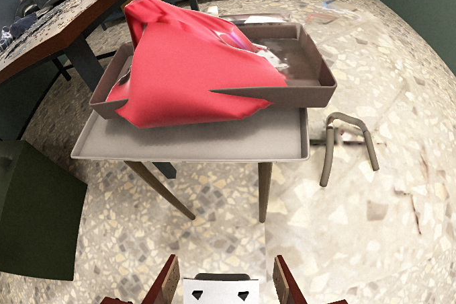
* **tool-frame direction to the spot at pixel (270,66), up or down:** up
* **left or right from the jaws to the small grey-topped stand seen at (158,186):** left
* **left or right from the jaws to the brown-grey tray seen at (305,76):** right
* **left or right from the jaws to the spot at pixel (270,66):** right
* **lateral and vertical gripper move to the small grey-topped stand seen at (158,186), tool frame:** left 17.5 cm / down 2.3 cm
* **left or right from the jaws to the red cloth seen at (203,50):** left
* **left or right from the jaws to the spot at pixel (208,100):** left
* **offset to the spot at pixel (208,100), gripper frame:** left 2.2 cm / up 14.4 cm / forward 9.8 cm
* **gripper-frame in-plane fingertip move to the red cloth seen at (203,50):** left 3.1 cm / up 21.2 cm
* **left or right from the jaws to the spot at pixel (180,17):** left
